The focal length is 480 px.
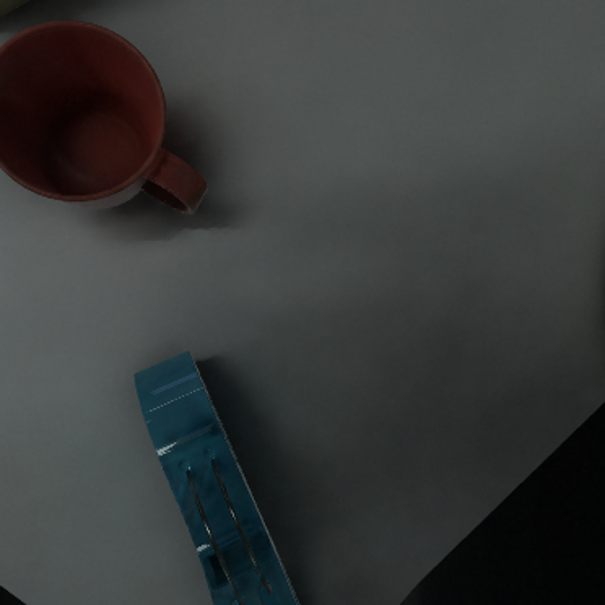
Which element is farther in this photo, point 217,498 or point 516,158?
point 516,158

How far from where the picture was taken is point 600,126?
242mm

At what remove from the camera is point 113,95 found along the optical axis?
18.1cm

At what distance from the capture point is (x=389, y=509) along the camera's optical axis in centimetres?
20.9

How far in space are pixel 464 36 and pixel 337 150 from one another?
8.2 cm

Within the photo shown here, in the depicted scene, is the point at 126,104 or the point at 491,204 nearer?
the point at 126,104

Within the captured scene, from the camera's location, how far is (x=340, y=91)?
8.41 inches

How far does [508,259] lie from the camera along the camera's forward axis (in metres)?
0.23

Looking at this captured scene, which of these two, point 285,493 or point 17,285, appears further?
point 285,493

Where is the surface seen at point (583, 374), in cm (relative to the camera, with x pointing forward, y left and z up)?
(23.3, -12.5, -3.2)

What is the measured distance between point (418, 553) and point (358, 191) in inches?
6.15

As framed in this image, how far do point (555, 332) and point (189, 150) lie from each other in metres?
0.18

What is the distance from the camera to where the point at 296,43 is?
0.21 m

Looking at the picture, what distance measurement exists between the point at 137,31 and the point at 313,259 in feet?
0.39

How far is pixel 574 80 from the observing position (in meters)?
0.24

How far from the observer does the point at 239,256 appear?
200mm

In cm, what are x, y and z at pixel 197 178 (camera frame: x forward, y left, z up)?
(16.5, 3.7, 4.3)

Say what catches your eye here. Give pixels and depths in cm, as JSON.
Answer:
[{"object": "blue slotted strip", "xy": [228, 537], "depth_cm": 15.2}, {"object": "red cup", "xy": [43, 91], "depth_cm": 16.7}]
